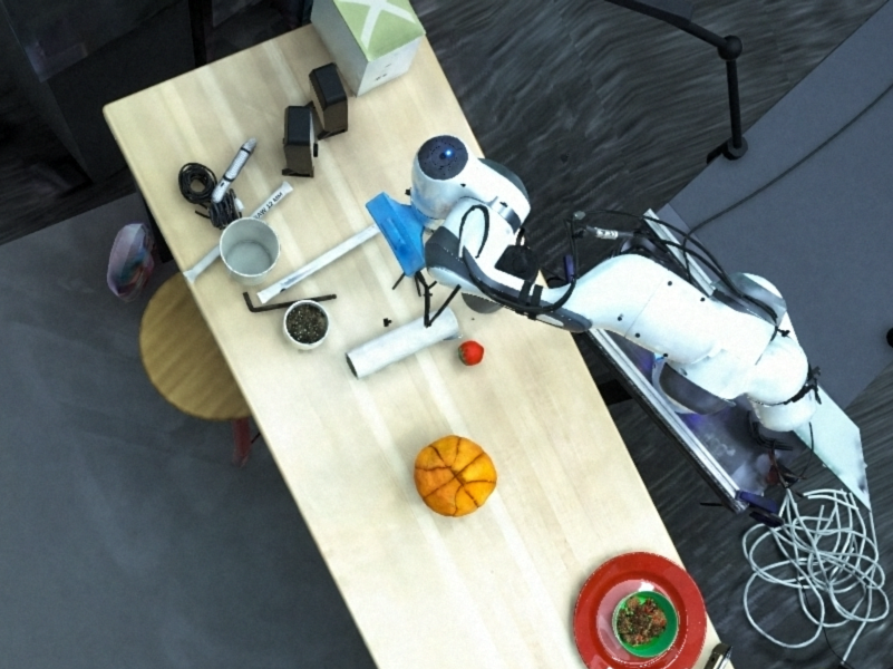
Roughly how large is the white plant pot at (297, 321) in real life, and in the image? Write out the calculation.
True span ≈ 8.6 cm
Edges: (306, 300), (306, 349)
Span in pixels = 349 − 300 = 49 px
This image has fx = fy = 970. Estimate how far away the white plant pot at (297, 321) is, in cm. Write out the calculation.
Depth = focal length × true span / span in pixels = 970 × 8.6 / 49 = 170.2 cm
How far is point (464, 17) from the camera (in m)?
2.857
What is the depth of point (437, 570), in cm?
174.3
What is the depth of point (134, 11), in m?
1.934
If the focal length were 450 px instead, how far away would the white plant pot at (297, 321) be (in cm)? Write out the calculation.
Depth = focal length × true span / span in pixels = 450 × 8.6 / 49 = 79.0 cm
